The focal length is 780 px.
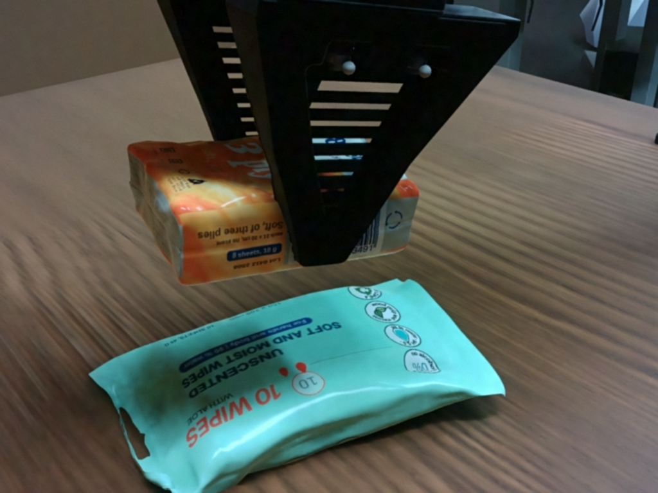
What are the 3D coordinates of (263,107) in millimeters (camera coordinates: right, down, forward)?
(-15, -32, 183)

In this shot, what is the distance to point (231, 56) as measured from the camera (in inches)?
9.48

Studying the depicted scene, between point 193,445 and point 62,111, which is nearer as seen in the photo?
point 193,445

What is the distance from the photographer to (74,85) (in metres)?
0.591

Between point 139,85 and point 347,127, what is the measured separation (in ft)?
1.385

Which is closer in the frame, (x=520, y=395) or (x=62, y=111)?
(x=520, y=395)

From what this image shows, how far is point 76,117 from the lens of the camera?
20.83 inches

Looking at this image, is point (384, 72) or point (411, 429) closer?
point (384, 72)

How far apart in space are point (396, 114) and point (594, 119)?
1.173ft

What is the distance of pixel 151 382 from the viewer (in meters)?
0.269

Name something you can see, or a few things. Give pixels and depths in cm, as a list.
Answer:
- orange tissue pack (175,194): 20.2 cm
- wet wipes packet (354,378): 25.0 cm

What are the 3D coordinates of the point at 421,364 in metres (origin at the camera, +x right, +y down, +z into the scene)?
(0.031, 0.040, 0.266)

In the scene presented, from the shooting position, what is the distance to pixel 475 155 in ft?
1.534

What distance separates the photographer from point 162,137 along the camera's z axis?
495 mm

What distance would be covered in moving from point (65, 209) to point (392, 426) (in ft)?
0.749

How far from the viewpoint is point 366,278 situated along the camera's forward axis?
1.127ft

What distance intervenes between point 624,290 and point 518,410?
0.098 metres

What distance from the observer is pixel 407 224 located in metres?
0.232
